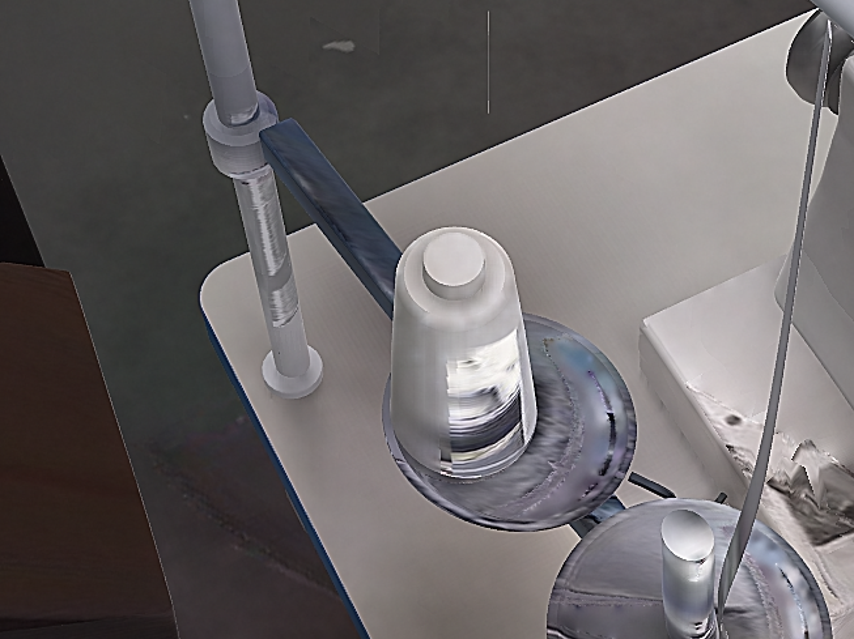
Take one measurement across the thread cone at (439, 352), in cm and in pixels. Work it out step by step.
True size ≈ 5.9 cm
Endpoints: (391, 352), (528, 352)
Apparent size = 528 - 391 = 137 px
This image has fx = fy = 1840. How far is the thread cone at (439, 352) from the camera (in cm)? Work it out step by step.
Depth = focal length × true size / apparent size = 1840 × 5.9 / 137 = 79.2 cm
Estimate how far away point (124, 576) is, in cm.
107.1
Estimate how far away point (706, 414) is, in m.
1.12
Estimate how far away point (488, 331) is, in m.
0.76
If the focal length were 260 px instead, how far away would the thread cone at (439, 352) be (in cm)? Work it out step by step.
Depth = focal length × true size / apparent size = 260 × 5.9 / 137 = 11.2 cm
